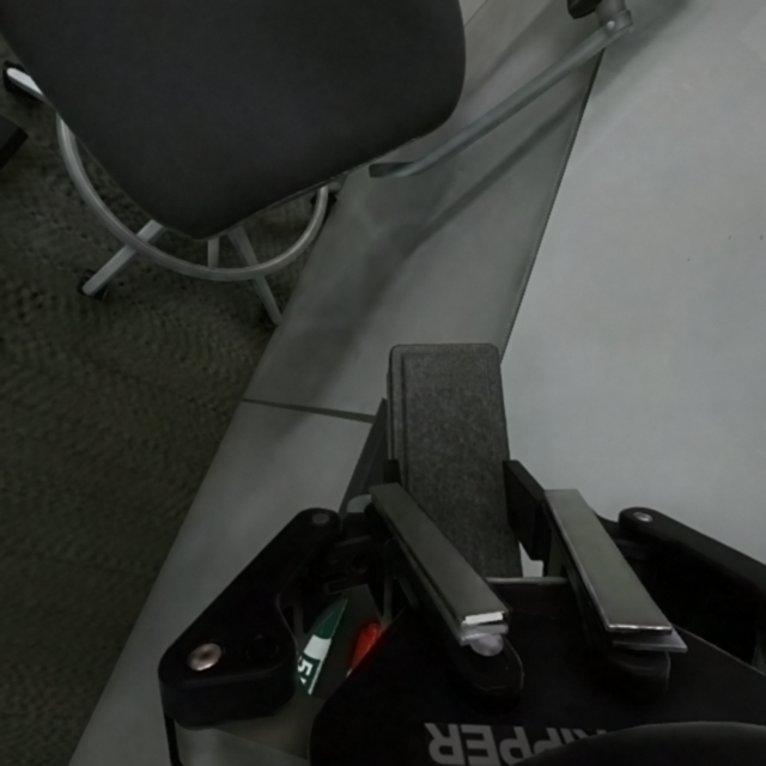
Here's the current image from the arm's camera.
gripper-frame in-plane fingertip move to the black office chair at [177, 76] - 20cm to the left, 26cm up.
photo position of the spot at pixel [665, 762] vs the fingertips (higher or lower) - Lower.
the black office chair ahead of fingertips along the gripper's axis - 24cm.
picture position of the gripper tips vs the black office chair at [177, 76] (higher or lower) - Lower.
